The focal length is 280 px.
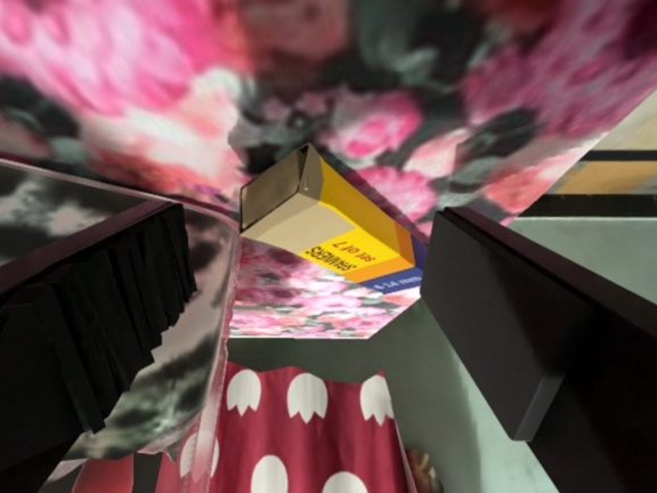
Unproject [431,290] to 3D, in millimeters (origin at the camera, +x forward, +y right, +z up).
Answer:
(80, 29, -12)

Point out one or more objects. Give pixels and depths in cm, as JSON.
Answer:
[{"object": "cardboard box", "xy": [317, 220], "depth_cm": 10.4}]

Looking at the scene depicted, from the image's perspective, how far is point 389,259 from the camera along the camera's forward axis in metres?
0.133

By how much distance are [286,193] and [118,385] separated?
2.59 inches

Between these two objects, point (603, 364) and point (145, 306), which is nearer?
point (603, 364)

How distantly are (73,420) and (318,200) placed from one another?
0.076 meters

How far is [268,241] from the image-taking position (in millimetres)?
114

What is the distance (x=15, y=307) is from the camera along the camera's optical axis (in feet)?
0.107

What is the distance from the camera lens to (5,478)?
34 millimetres

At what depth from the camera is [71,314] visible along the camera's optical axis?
0.130 ft

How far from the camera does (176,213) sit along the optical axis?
0.070 meters

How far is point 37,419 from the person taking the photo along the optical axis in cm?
3.7

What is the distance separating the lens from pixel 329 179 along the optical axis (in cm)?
10.1

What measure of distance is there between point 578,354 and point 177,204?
0.280 ft

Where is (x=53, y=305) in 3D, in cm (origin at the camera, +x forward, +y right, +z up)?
(3.7, -3.7, -0.8)

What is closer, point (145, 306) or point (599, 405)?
point (599, 405)

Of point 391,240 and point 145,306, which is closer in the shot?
point 145,306
